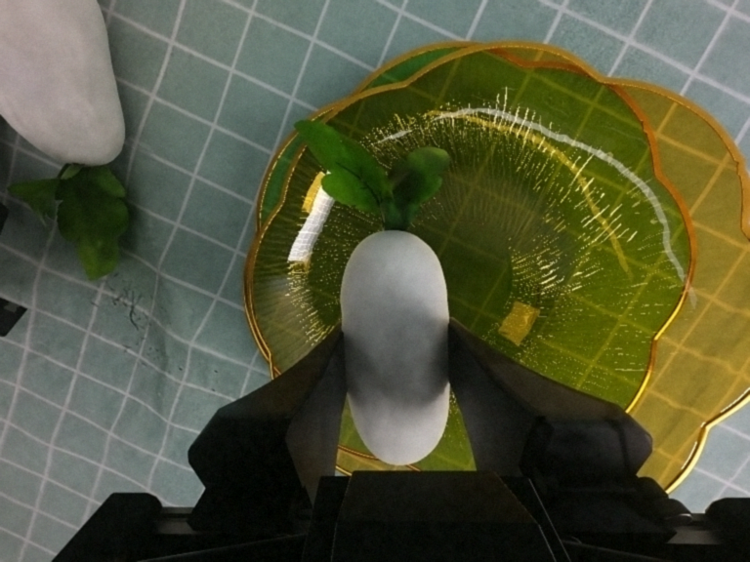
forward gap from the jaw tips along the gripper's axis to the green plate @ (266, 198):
0.03 metres.
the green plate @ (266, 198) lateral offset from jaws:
0.07 metres to the left.
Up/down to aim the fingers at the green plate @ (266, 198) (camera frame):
Up.
